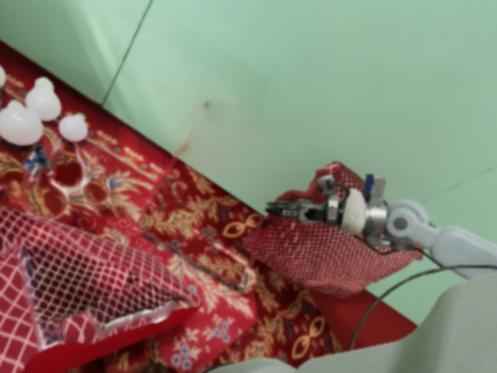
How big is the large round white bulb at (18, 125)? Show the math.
Real size ≈ 7.7 cm
Edge pixels: (5, 139), (32, 112)
Size in pixels = √((32 - 5)² + (139 - 112)²) = 38 px
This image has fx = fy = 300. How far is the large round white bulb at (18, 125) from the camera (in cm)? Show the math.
Depth = focal length · real size / size in pixels = 300 · 7.7 / 38 = 60.8 cm
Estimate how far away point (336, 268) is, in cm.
96.7
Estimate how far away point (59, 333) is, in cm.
42.1
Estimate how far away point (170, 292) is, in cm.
57.4
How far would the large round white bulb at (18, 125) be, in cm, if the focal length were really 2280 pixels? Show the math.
Depth = focal length · real size / size in pixels = 2280 · 7.7 / 38 = 462.0 cm
